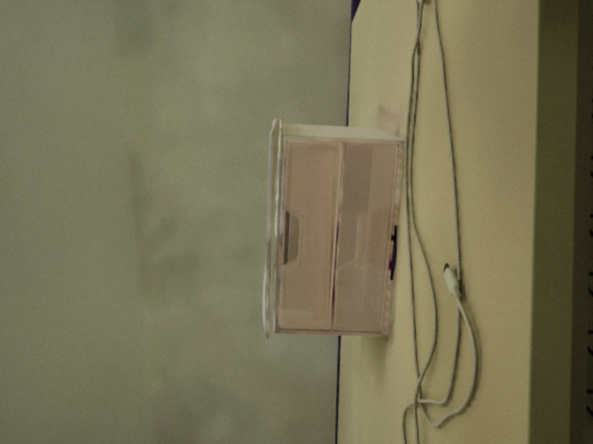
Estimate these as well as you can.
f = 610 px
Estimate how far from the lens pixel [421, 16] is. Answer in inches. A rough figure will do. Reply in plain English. The estimated depth of pixel [421, 16] from the camera is 23 inches.
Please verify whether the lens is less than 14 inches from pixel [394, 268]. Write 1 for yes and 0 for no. 0
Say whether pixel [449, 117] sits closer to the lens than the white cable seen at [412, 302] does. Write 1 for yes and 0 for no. 1
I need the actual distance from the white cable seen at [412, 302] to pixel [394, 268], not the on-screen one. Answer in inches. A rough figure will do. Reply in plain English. The estimated distance from pixel [394, 268] to the white cable seen at [412, 302] is 4 inches.
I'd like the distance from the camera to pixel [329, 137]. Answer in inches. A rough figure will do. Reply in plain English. The range from the camera to pixel [329, 137] is 25 inches.
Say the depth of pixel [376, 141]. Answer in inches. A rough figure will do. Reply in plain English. Pixel [376, 141] is at a depth of 26 inches.
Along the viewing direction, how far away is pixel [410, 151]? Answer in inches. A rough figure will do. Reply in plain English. The camera sees pixel [410, 151] at a depth of 24 inches.
